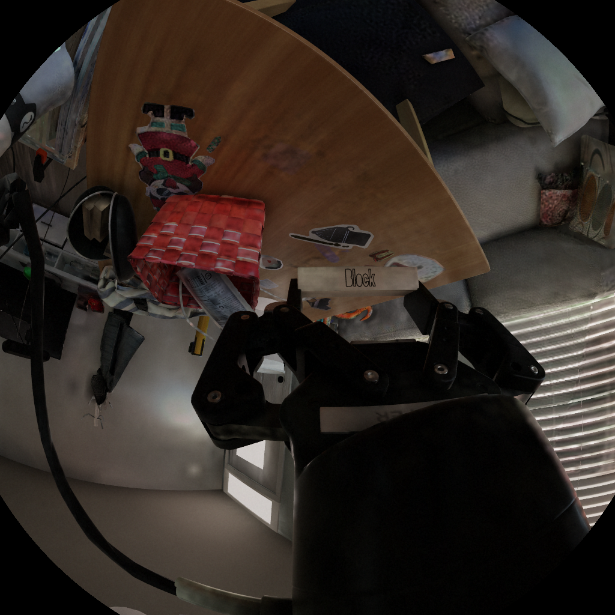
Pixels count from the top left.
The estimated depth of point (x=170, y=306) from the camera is 46.3 cm.
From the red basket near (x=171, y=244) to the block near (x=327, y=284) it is 14.9 cm.
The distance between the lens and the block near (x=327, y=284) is 14.3 cm.
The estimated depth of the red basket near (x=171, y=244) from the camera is 19.4 cm.
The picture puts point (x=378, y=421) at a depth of 6.3 cm.
